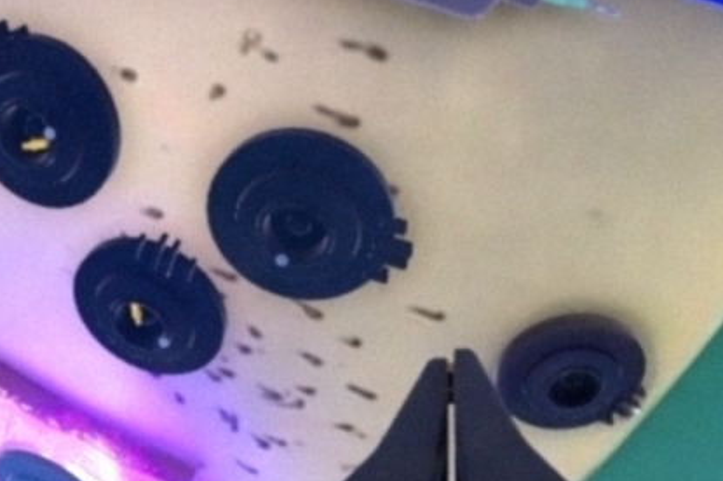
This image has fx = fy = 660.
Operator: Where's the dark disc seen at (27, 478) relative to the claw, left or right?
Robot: Left
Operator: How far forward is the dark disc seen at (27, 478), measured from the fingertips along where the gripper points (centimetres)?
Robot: 5.5 centimetres
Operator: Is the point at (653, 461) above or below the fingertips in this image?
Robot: Below
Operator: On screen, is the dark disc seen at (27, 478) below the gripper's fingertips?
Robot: Yes
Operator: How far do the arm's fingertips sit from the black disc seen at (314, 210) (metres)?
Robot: 0.075 metres
